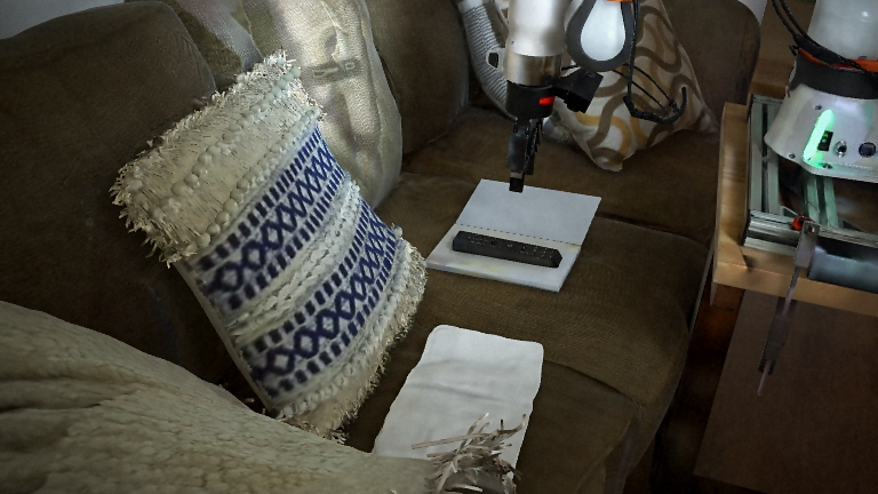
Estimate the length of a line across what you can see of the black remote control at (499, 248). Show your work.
Physical span ≈ 18.2 cm
Edge pixels: (453, 240), (562, 259)
Span in pixels = √((562 − 453)² + (259 − 240)²) = 111 px
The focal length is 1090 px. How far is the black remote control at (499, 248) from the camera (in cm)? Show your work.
Depth = focal length × physical span / span in pixels = 1090 × 18.2 / 111 = 178.7 cm
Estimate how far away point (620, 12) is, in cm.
149.9
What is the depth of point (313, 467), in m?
0.915
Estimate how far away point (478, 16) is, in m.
2.249
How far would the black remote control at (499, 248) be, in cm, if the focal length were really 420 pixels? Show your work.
Depth = focal length × physical span / span in pixels = 420 × 18.2 / 111 = 68.9 cm
